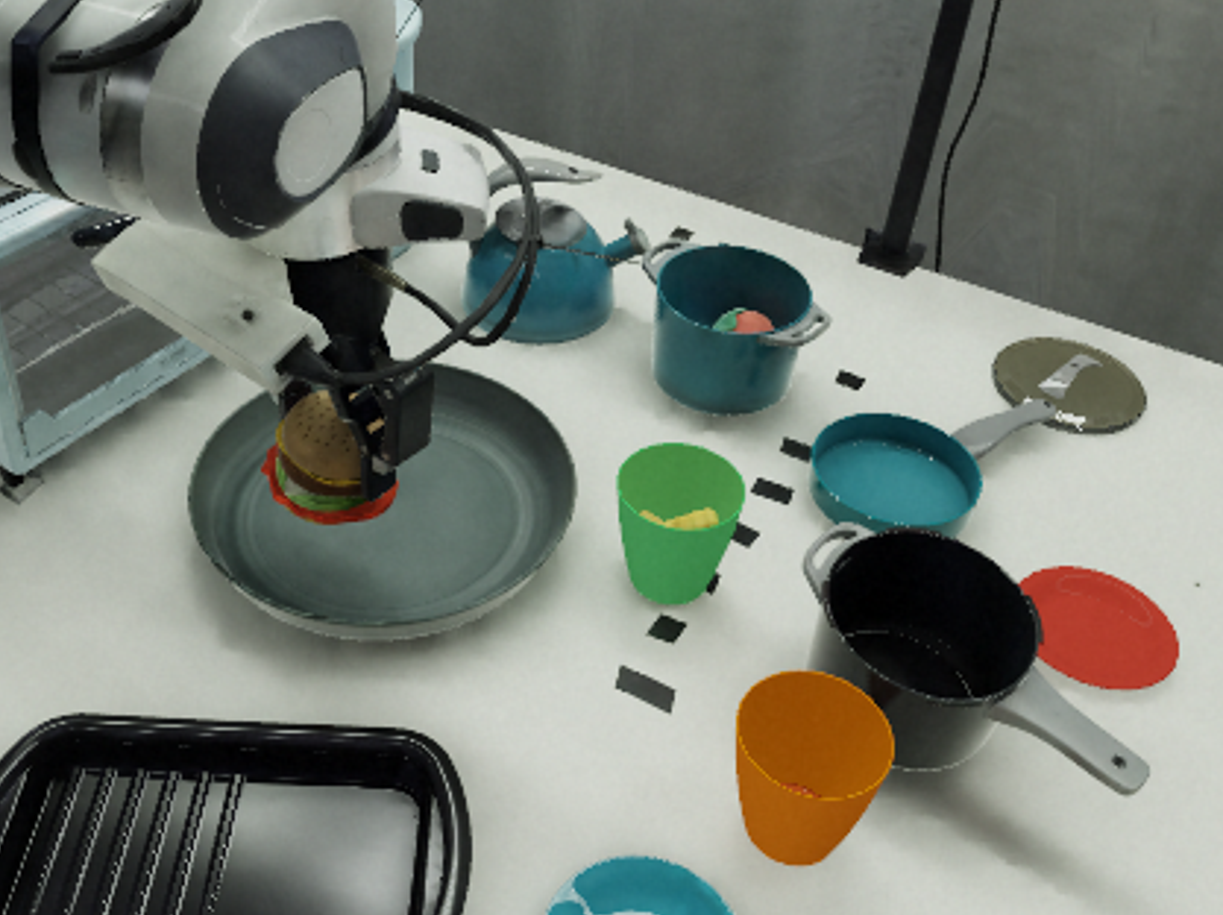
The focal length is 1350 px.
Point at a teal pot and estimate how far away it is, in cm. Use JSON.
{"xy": [684, 350], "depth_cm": 96.9}
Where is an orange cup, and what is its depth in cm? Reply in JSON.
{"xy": [846, 752], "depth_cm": 71.5}
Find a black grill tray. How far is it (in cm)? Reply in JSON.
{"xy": [368, 901], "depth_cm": 68.1}
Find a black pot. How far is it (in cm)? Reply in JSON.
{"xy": [887, 626], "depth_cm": 82.1}
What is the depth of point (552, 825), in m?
0.721
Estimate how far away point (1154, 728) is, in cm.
78.0
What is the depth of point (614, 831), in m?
0.719
